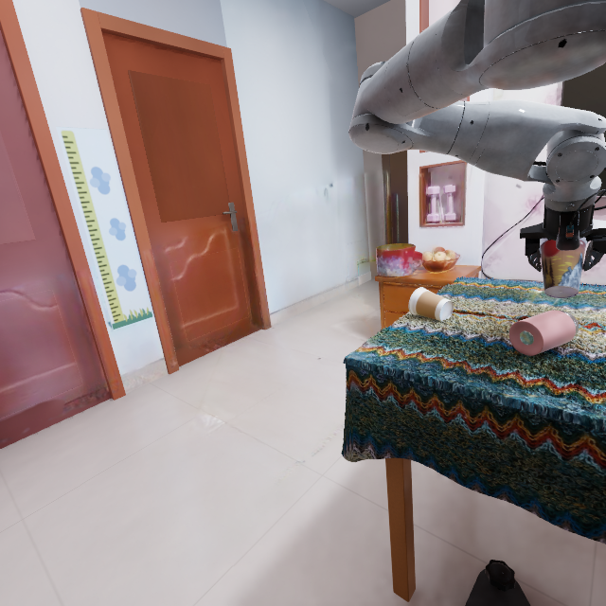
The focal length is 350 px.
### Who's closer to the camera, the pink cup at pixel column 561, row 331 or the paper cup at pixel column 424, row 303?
pink cup

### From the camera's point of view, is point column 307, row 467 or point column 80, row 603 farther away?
point column 307, row 467

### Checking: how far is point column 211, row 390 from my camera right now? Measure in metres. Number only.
2.10

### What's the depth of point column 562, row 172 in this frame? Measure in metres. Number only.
0.56

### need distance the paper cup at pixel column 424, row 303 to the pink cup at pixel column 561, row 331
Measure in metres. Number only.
0.29

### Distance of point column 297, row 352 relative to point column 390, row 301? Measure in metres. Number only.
0.73

